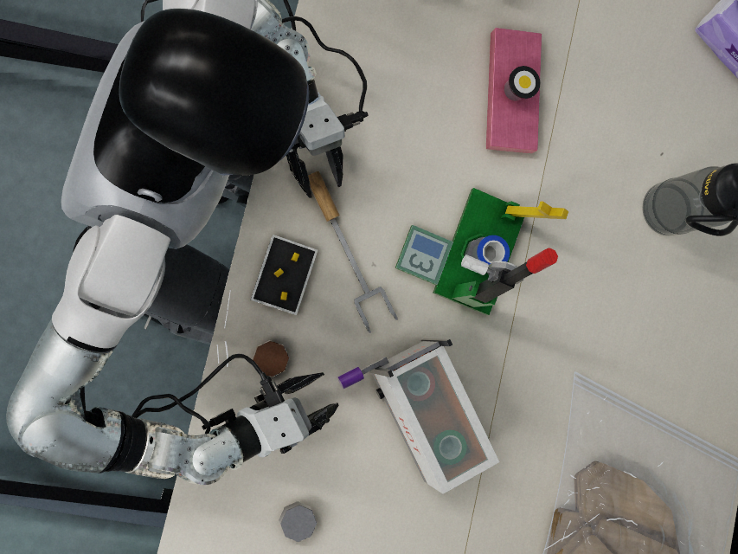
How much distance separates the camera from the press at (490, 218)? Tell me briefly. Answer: From where the picture was taken, the press at (490, 218) is about 46.3 inches away.
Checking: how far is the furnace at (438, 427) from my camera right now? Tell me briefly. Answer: The distance between the lens and the furnace at (438, 427) is 41.7 inches.
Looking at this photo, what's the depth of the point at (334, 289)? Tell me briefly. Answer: Measured from the camera, the point at (334, 289) is 44.8 inches away.
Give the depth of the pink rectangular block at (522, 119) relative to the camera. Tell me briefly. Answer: The pink rectangular block at (522, 119) is at a depth of 46.6 inches.
